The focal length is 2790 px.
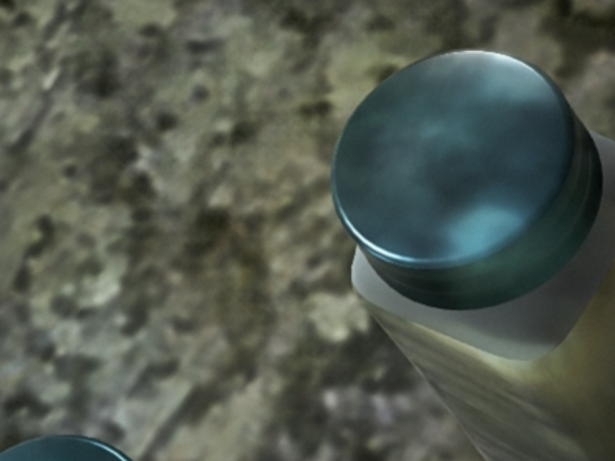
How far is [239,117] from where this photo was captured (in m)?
0.636

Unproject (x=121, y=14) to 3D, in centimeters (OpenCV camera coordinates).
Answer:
(-4.4, -5.2, 66.5)

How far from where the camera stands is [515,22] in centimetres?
62.1

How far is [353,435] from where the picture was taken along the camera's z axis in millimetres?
584

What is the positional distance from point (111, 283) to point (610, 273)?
17.8cm

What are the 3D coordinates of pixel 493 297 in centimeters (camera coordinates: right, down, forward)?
(3.1, 1.1, 46.6)

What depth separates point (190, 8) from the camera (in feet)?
2.157

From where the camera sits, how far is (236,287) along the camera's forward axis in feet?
2.013

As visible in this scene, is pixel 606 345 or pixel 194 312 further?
pixel 194 312

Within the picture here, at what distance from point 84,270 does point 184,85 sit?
1.99 inches

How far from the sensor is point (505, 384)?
0.488 m

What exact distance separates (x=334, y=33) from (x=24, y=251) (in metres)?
0.087

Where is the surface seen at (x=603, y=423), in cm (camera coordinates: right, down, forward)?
(5.2, 3.4, 49.5)

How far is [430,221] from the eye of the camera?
46.1cm

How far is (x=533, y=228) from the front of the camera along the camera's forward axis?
0.455 meters

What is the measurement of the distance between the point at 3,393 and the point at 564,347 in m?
0.188

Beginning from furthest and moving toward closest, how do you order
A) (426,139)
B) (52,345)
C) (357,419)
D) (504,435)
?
(52,345), (357,419), (504,435), (426,139)

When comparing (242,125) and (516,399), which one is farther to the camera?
(242,125)

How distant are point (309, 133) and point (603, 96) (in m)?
0.068

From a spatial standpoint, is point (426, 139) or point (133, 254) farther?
point (133, 254)

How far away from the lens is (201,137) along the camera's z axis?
0.638 metres

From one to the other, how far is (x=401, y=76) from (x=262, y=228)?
146mm

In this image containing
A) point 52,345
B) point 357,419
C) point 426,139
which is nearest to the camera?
point 426,139
